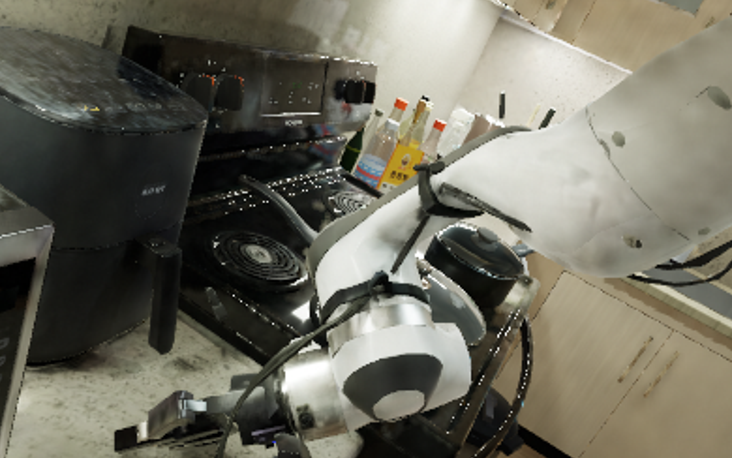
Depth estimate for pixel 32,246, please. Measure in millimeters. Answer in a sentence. It's roughly 404 mm from the lens.
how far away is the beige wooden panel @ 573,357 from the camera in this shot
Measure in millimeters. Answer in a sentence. I'd say 2232 mm.
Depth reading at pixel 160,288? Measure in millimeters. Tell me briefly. About 671 mm from the camera.
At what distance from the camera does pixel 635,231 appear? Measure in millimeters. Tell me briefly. 347 mm.
